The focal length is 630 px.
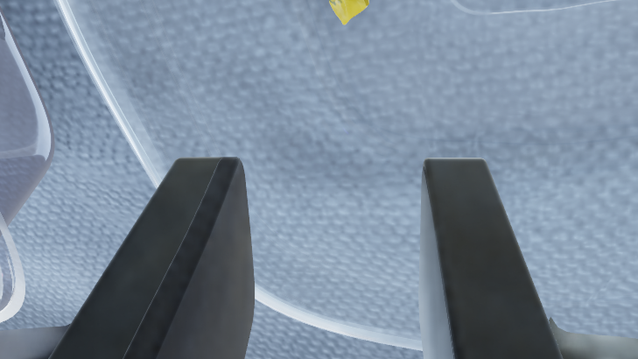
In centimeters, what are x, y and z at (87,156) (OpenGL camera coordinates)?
(-8.0, 0.8, -22.4)

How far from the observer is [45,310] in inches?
11.74

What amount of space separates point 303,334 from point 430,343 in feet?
0.629

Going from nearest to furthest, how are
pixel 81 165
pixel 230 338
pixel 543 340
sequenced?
pixel 543 340
pixel 230 338
pixel 81 165

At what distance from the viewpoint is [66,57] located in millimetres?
198

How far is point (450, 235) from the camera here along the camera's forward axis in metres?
0.052

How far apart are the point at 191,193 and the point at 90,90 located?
157 mm

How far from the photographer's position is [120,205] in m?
0.235

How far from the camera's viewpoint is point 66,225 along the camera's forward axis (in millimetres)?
256

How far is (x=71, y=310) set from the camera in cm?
29.1

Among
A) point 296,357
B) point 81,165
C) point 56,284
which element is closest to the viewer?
point 81,165

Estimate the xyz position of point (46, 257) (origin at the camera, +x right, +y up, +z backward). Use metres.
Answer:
(-0.113, -0.033, -0.271)

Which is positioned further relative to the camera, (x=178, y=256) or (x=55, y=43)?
(x=55, y=43)

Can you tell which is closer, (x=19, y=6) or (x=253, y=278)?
(x=253, y=278)

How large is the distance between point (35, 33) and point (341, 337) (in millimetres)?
148

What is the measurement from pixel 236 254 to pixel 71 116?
0.167 metres

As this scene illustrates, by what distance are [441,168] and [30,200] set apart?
0.744 ft

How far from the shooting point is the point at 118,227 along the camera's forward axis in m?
0.245

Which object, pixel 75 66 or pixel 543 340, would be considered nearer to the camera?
pixel 543 340

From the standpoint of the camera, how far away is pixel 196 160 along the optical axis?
0.068 metres

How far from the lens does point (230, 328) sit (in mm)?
63

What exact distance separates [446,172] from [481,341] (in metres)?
0.025

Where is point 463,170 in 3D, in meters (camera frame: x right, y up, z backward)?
(0.015, 0.001, -0.064)
